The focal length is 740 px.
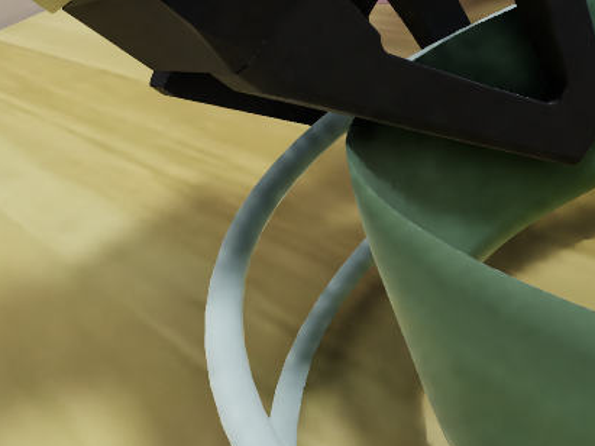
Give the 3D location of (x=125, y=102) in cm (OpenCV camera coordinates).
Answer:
(-7.3, -5.0, 32.0)

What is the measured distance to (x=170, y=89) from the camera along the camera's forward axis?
0.154 meters

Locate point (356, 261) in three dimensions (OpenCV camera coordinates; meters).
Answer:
(0.013, 0.009, 0.167)

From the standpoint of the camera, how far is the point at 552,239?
17.1cm

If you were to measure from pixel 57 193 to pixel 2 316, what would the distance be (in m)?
0.070

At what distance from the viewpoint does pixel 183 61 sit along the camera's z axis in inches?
5.18

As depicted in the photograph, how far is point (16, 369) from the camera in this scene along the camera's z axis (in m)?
0.175

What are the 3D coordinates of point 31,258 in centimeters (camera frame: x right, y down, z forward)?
(-8.0, 1.1, 22.2)

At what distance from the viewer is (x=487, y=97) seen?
0.136 meters

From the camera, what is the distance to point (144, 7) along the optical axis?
0.414ft

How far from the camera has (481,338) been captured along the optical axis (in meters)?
0.085

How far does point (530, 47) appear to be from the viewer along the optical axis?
149 mm

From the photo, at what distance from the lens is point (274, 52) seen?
10.5cm
